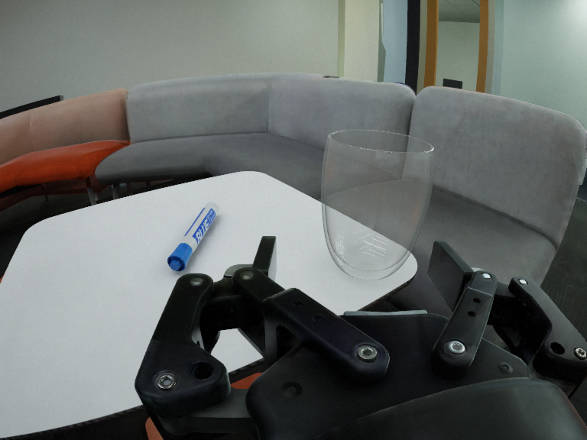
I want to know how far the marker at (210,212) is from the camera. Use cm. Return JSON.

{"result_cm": 32.9}

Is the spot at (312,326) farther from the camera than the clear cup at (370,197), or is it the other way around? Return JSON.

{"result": "clear cup at (370,197)"}

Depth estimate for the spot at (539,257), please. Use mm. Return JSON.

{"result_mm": 594}

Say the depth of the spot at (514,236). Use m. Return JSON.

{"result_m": 0.685}

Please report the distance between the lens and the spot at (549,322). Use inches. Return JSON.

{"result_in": 3.0}

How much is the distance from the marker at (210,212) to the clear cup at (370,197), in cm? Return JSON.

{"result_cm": 19.9}

